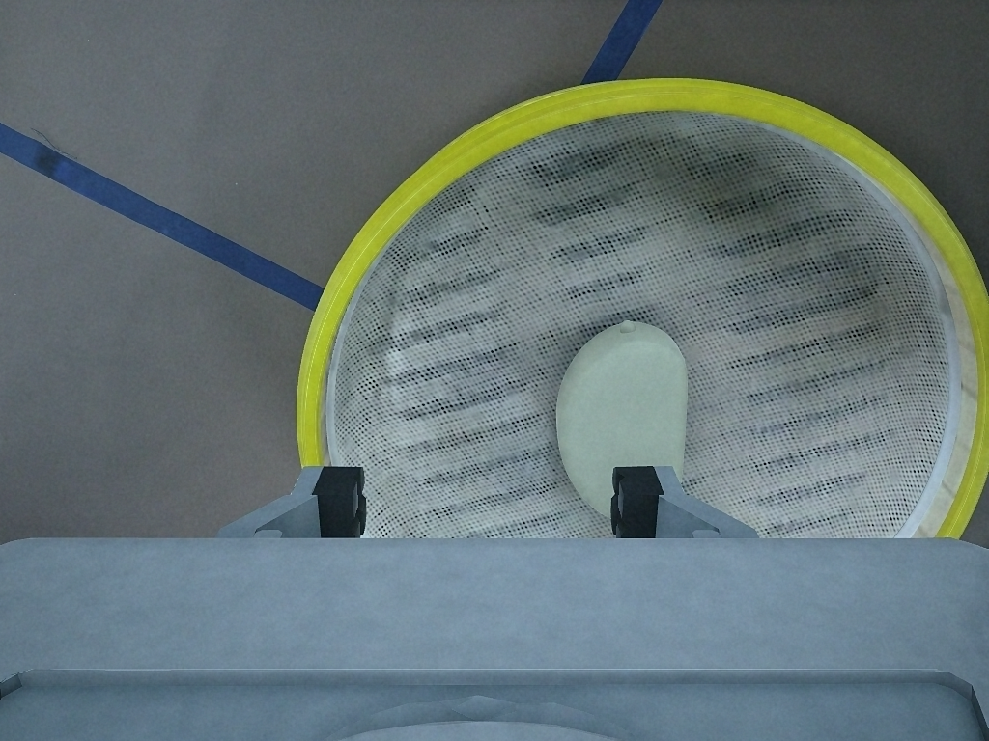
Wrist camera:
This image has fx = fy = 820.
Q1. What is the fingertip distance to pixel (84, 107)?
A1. 202 mm.

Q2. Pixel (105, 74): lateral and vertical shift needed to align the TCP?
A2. Left by 132 mm, up by 97 mm.

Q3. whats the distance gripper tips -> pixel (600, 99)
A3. 108 mm.

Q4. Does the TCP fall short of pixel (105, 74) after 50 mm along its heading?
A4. Yep.

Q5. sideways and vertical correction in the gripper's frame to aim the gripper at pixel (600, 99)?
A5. Right by 30 mm, up by 93 mm.

